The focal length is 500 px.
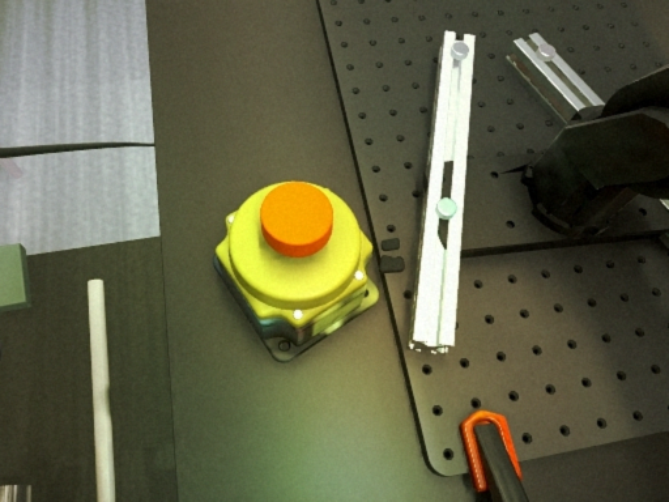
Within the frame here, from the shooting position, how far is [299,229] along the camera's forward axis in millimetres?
263

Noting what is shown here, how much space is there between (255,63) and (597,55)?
1.000ft

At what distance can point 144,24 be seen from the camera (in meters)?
1.561

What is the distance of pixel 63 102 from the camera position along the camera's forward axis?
141.4 cm

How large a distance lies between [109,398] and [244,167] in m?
0.894

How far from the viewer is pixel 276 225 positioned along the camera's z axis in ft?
0.863

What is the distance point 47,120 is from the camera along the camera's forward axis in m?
1.385

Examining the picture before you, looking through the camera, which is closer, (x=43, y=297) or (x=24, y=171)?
(x=43, y=297)

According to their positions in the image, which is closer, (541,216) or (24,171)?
(541,216)

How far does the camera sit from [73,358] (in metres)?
1.130

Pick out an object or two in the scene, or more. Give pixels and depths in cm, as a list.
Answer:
- emergency stop button (280, 273): 28.3 cm

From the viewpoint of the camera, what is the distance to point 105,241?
4.110 feet

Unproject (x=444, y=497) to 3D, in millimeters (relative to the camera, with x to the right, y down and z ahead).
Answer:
(66, 148, 301)

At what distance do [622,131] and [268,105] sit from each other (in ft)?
0.859

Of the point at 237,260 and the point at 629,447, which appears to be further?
the point at 629,447

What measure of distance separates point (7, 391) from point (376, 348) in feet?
3.551

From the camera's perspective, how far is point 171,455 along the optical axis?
106.5 cm

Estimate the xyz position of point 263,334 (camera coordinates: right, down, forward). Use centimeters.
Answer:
(-4.4, 5.2, 31.4)
